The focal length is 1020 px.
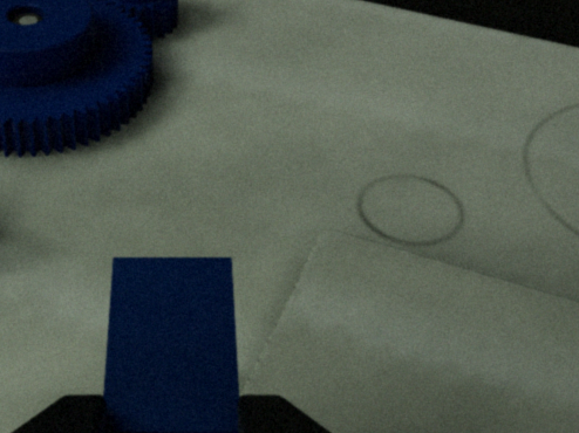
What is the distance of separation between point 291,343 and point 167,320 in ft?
0.283

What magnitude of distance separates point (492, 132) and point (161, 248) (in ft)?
0.296

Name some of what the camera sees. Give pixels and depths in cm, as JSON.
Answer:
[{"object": "large blue gear", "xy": [93, 62], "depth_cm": 24.9}]

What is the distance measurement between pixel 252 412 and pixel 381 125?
6.83 inches

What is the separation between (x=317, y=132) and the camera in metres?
0.250

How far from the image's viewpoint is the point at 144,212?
8.84 inches

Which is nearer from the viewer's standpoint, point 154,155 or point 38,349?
point 38,349

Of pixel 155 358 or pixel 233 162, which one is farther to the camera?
pixel 233 162

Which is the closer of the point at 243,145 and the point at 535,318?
the point at 535,318

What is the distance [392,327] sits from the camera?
0.187 meters

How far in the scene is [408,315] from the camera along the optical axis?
7.46 inches

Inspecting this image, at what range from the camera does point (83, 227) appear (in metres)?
0.219

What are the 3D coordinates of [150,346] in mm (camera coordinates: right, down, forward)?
(-13, 12, 95)

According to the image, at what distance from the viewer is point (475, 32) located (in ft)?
0.950

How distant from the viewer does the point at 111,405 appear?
3.54 inches

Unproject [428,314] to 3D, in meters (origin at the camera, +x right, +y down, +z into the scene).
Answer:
(0.025, 0.018, 0.190)

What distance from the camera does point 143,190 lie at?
230 mm
